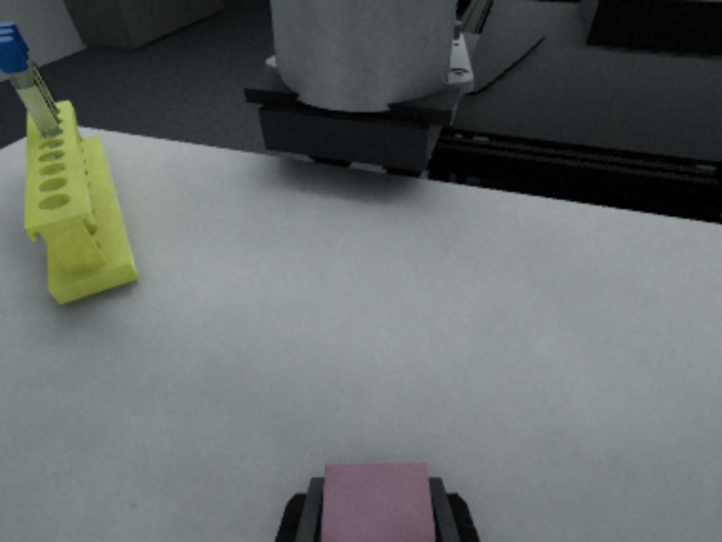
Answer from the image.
Work out whether the spot at pixel x=430, y=415 or the test tube rack seen at x=78, y=272 is the more distant one.
1) the test tube rack seen at x=78, y=272 2) the spot at pixel x=430, y=415
1
Kindly provide the distance between the test tube rack seen at x=78, y=272 and the spot at pixel x=641, y=310.
1) 8.9 centimeters 2) 33.6 centimeters 3) 17.3 centimeters 4) 65.5 centimeters
2
Camera distance of the spot at pixel x=532, y=213?
1) 31.0 centimeters 2) 63.2 centimeters
1
So how far is the spot at pixel x=656, y=362 from the spot at pixel x=42, y=520?
1) 29.2 centimeters 2) 9.7 centimeters 3) 50.9 centimeters 4) 16.8 centimeters
1
Tell me how far into the scene the spot at pixel x=664, y=242 sits, measured from the camera.
1) 28.3 centimeters 2) 58.4 centimeters
1
